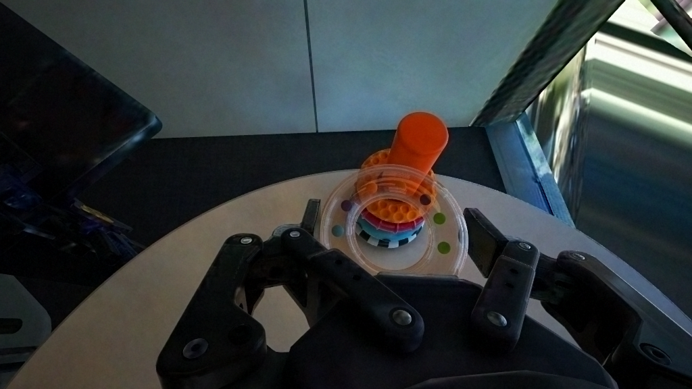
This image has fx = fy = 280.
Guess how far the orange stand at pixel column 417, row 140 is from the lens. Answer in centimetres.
It's 21 cm away.
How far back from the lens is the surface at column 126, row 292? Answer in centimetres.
I'd say 34 cm.
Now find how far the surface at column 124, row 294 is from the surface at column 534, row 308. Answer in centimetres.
About 51 cm, straight-line.
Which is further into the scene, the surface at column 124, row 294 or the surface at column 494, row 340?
I'd go with the surface at column 124, row 294.
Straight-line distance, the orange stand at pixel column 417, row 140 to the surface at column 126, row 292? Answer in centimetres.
About 38 cm apart.
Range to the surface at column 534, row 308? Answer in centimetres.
35 cm or so.
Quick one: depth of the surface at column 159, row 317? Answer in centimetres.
It's roughly 33 cm from the lens.
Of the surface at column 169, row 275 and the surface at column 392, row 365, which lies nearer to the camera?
The closer one is the surface at column 392, row 365.
